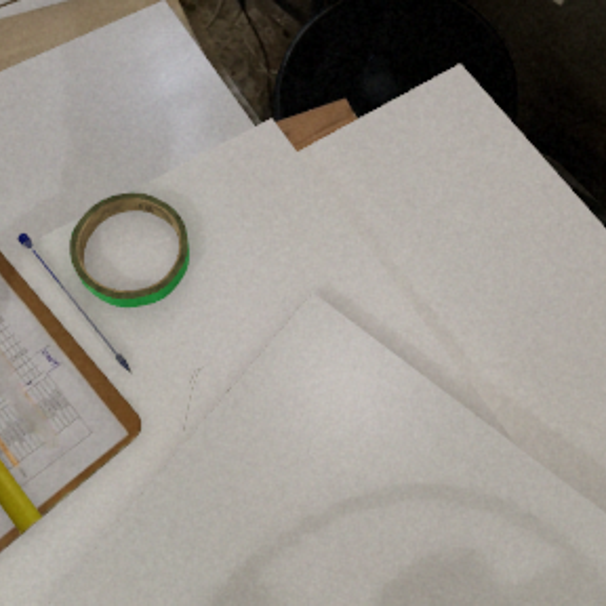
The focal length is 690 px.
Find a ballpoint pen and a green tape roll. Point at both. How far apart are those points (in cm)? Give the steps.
Ballpoint pen: pixel (45, 268), depth ≈ 52.5 cm
Green tape roll: pixel (160, 211), depth ≈ 54.1 cm
Offset in the image plane ≈ 9.7 cm
Depth offset = 54.1 − 52.5 = 1.6 cm
Straight-line distance = √(offset in the image plane² + depth offset²) = √(9.7² + 1.6²) = 9.8 cm
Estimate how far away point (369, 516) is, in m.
0.466
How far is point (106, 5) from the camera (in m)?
0.863
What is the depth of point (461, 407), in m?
0.496
